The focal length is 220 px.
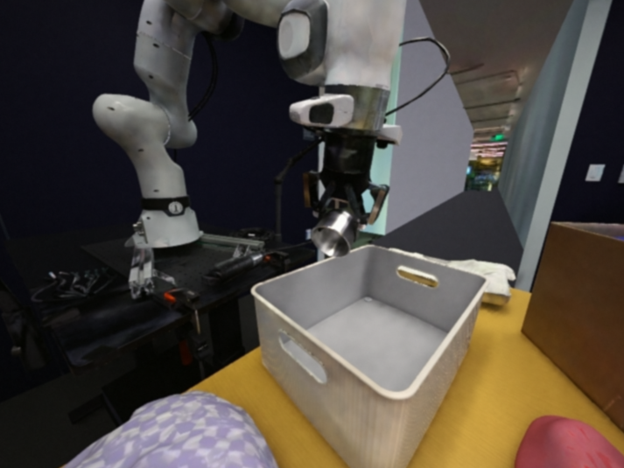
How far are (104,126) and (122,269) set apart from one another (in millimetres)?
350

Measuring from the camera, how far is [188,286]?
0.526 m

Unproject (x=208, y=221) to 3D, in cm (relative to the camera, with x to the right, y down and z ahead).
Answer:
(-76.9, -9.3, 171.6)

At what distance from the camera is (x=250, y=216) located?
1.969 metres

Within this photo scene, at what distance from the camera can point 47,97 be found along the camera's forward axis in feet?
3.552

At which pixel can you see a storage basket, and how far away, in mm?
(326, 326), 536 mm

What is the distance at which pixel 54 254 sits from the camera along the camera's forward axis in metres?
0.744

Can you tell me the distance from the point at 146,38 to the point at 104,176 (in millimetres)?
1066

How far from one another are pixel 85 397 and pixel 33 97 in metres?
1.438

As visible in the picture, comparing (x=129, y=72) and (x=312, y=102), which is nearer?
(x=312, y=102)

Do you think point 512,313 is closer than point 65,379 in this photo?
Yes

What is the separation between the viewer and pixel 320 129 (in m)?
0.418

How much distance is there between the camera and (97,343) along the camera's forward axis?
1.228ft

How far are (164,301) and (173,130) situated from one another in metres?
0.466

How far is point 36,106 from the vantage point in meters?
1.065

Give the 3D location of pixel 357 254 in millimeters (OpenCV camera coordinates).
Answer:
(126, 55, 604)

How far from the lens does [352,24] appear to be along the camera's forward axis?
23.9 cm

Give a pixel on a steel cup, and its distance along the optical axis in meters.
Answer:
[333,236], 0.435 meters
